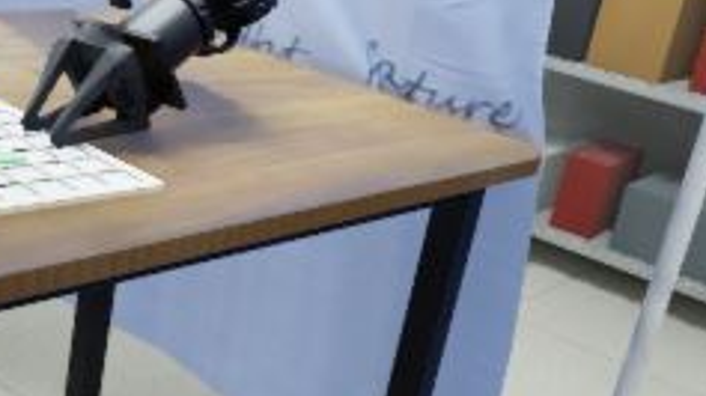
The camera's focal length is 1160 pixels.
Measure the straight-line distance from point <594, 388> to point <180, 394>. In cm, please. Somewhere around 90.1 cm.
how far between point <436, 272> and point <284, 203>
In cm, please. They're about 34.0 cm apart.
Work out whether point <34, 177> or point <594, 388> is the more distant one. Point <594, 388> is the more distant one.
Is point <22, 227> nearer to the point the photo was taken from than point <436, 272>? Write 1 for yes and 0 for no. 1
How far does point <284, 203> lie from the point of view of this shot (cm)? Point <284, 203> sits about 84.4 cm away.
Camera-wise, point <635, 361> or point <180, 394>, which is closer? That would be point <635, 361>.
